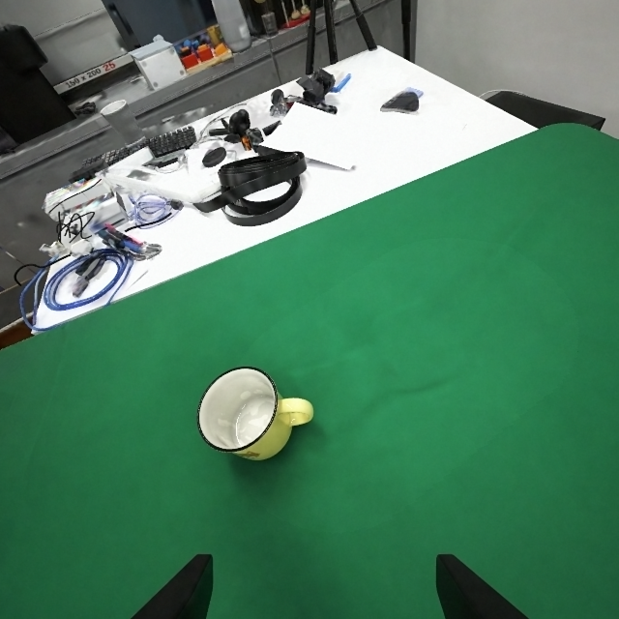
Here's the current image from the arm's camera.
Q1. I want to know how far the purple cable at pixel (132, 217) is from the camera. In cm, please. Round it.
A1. 84cm

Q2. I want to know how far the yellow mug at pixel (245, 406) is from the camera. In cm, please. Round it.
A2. 43cm

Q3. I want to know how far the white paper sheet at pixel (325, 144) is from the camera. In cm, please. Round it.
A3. 81cm

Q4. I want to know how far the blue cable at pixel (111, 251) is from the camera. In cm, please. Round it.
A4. 77cm

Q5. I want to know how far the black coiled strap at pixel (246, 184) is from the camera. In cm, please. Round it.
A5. 67cm

